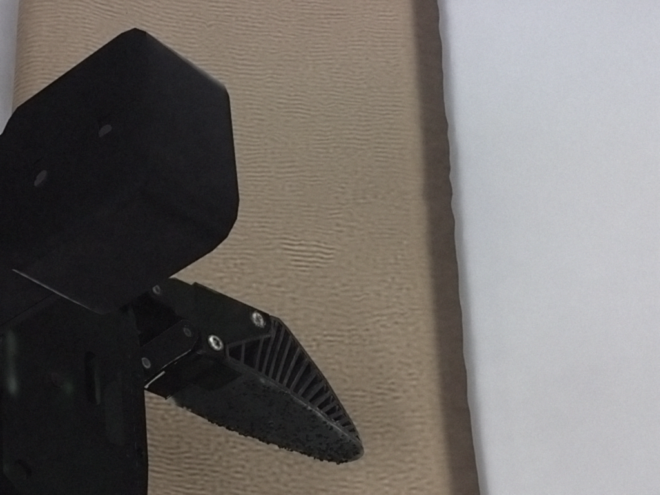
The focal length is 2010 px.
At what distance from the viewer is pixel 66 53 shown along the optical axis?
0.756m

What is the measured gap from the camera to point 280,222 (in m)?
0.740

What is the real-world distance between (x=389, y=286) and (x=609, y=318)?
0.084m

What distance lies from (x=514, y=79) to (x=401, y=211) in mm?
88

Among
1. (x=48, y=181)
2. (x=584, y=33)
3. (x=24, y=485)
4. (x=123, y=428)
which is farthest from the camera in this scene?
(x=584, y=33)

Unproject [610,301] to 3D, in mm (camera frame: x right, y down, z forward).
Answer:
(104, 20, 748)

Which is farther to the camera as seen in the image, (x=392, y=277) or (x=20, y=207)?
(x=392, y=277)

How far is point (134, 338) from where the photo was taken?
21.67 inches

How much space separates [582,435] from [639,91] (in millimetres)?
158

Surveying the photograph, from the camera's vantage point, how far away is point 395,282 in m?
0.730

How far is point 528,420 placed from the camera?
0.718 metres

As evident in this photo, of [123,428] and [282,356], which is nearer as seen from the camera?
[123,428]

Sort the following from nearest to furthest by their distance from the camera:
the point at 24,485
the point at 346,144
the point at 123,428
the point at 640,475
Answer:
the point at 24,485, the point at 123,428, the point at 640,475, the point at 346,144

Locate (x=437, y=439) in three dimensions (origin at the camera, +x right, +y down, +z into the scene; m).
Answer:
(0.037, 0.067, 0.697)

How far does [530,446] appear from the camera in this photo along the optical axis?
71.2 cm

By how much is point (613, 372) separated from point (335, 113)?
0.475ft

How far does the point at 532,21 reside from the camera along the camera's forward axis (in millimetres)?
816

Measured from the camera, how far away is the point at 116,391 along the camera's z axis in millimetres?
534

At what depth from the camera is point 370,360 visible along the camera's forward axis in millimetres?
713

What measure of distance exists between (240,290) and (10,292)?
27.1 cm

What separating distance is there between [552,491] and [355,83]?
0.180m

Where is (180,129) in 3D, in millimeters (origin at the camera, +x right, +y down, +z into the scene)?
(-32, -26, 437)

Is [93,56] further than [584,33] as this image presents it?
No
